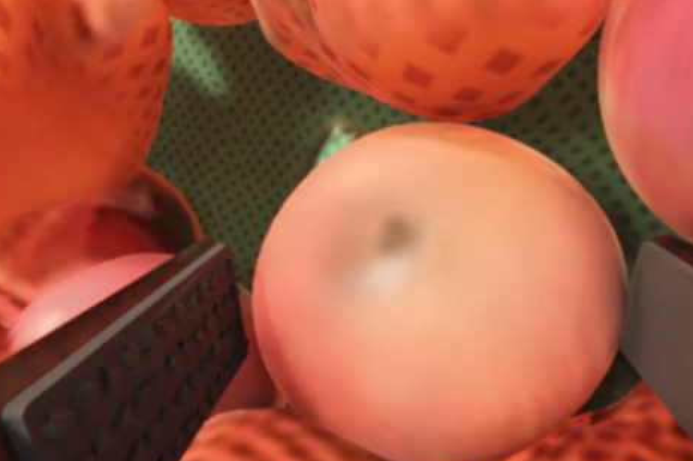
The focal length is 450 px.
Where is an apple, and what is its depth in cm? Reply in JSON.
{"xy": [472, 280], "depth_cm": 7.4}
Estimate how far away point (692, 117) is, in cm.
6.3
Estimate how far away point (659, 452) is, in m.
0.085
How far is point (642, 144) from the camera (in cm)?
7.4
